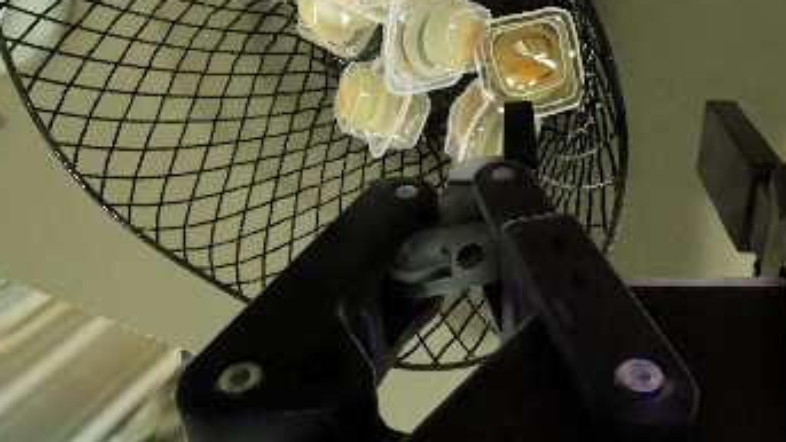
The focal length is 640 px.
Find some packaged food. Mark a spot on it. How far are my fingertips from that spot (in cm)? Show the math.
Where the fingertips would meet: at (614, 132), depth: about 17.0 cm
Packaged food: at (431, 37), depth: about 23.3 cm
Forward = object depth - fingertip depth = 23.3 - 17.0 = 6.3 cm
Right of the fingertips: about -5.3 cm
Down from the fingertips: about -3.6 cm
Total distance = sqrt(forward^2 + right^2 + down^2) = sqrt(6.3^2 + (-5.3)^2 + (-3.6)^2) = 9.0 cm
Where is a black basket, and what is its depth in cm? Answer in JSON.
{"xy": [585, 5], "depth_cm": 13.7}
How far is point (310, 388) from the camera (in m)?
0.078
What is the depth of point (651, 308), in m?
0.092
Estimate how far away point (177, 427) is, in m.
0.899
